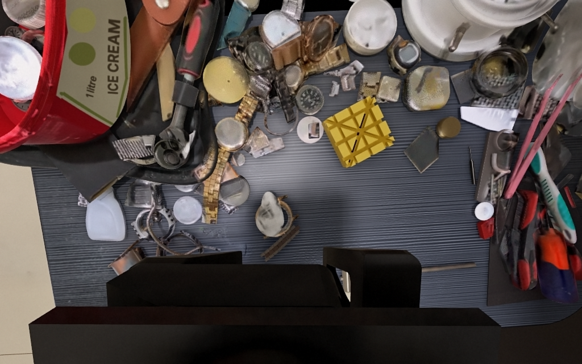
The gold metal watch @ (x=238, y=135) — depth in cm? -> About 21.1cm
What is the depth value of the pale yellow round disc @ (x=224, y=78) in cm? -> About 20.2cm
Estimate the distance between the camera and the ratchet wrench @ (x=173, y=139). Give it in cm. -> About 19.1cm
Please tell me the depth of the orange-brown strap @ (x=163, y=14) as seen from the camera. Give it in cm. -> About 18.1cm
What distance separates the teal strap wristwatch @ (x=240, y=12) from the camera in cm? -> About 20.5cm
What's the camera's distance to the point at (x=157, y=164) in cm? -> About 20.6cm
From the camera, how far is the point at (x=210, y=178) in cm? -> About 21.7cm
